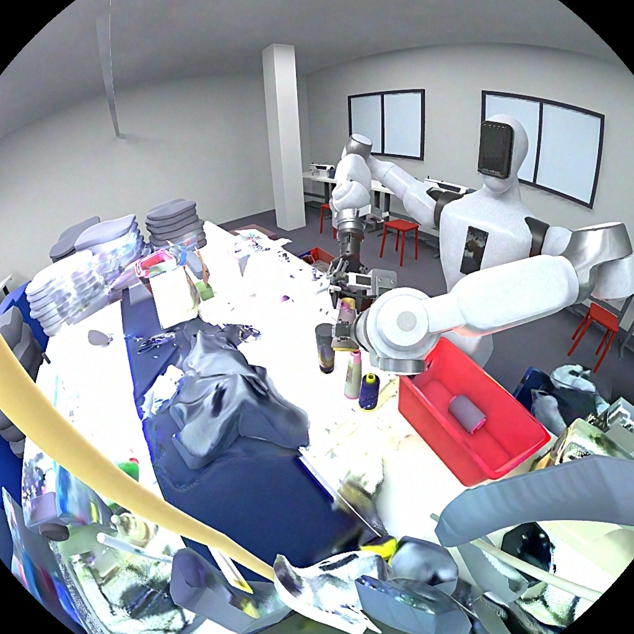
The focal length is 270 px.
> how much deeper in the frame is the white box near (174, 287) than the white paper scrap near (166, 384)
It's 21.1 cm deeper.
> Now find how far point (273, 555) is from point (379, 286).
Roughly 58.5 cm.
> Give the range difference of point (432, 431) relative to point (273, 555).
It's 15.1 cm farther away.
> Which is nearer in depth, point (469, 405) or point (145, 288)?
That would be point (469, 405).
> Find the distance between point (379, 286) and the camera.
It's 39.1 cm away.
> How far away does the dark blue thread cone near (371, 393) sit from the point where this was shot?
I'd estimate 67.4 cm.
